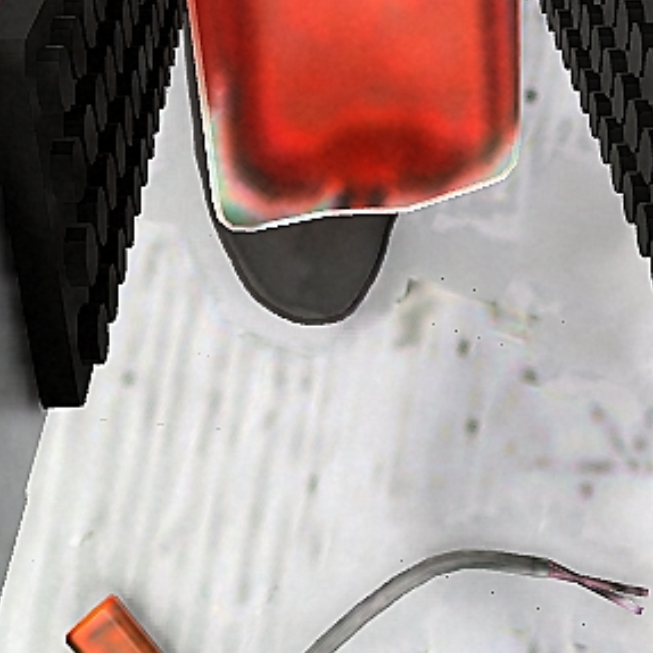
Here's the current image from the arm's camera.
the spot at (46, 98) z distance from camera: 64 mm
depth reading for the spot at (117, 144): 79 mm
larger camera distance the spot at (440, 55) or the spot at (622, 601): the spot at (622, 601)
